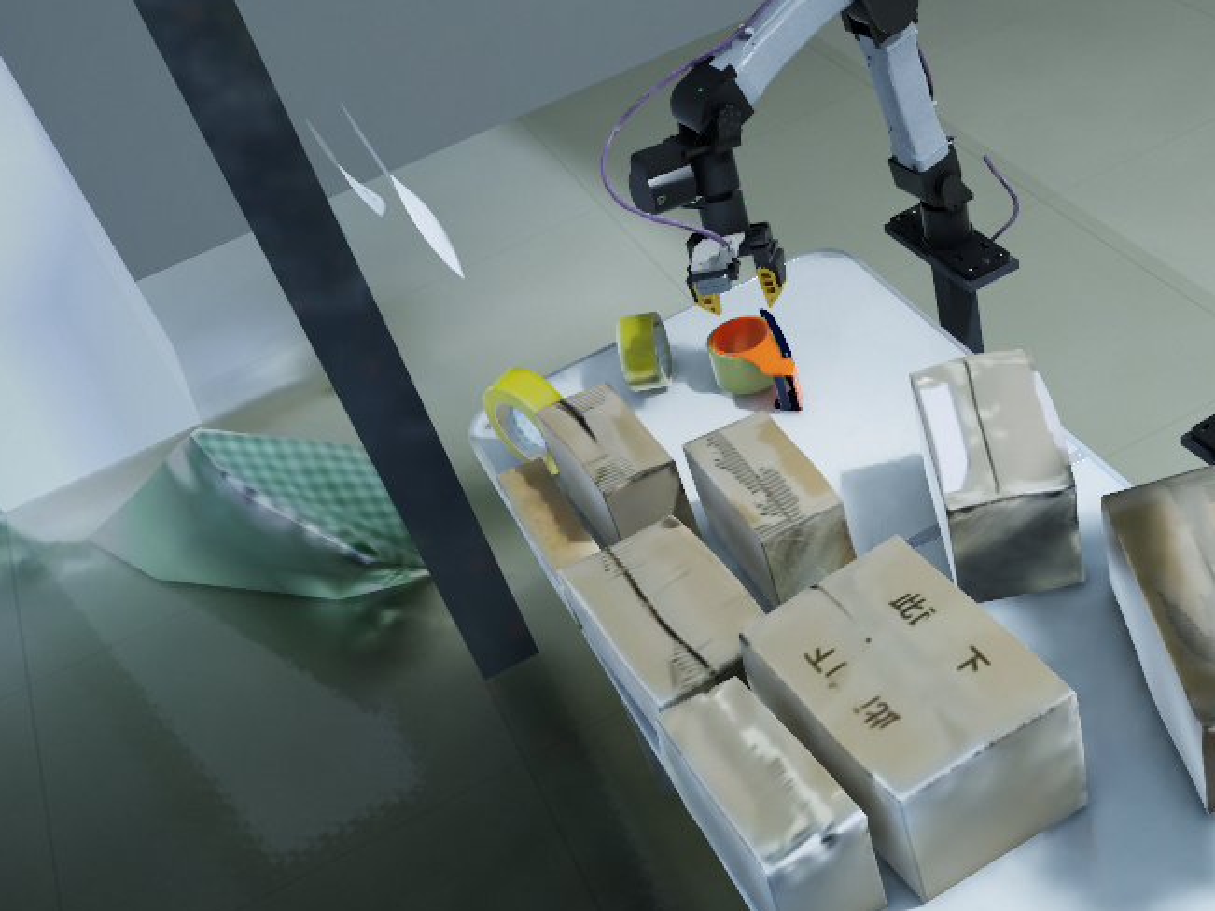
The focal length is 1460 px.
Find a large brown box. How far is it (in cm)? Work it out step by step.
Pixel: (855, 656)
Edge pixels: (823, 578), (1030, 839)
Size in pixels = sqrt((1030 - 823)^2 + (839 - 578)^2) = 333 px
Physical size: about 29.9 cm
Distance = focal length * physical size / size in pixels = 1460 * 29.9 / 333 = 131.1 cm
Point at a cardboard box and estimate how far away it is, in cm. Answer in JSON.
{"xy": [982, 490], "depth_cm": 143.6}
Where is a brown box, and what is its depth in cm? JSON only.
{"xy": [803, 536], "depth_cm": 149.1}
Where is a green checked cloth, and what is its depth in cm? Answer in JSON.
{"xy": [202, 531], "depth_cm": 281.9}
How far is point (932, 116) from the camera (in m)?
1.84
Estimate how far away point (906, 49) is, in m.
1.75
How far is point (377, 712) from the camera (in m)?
2.64
